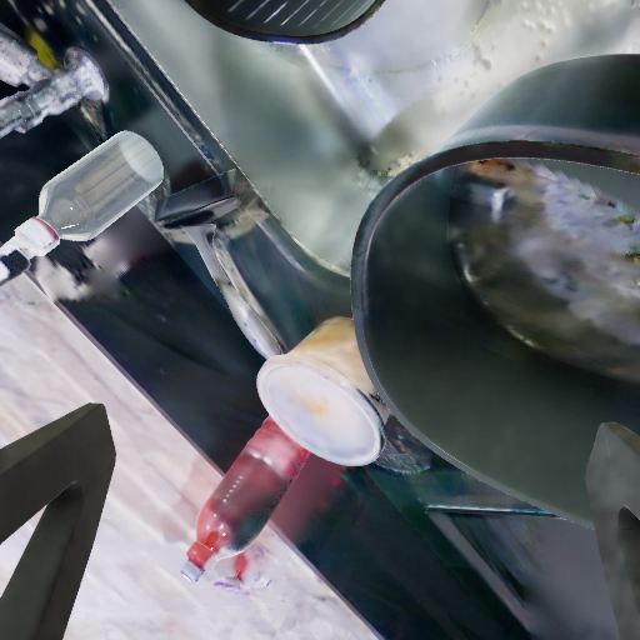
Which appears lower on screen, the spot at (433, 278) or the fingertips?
the fingertips
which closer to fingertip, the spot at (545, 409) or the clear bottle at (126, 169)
spot at (545, 409)
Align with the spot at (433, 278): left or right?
right
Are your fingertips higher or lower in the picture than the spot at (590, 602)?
higher
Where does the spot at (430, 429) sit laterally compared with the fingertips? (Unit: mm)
right 48
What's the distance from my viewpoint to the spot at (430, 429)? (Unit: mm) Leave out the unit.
382
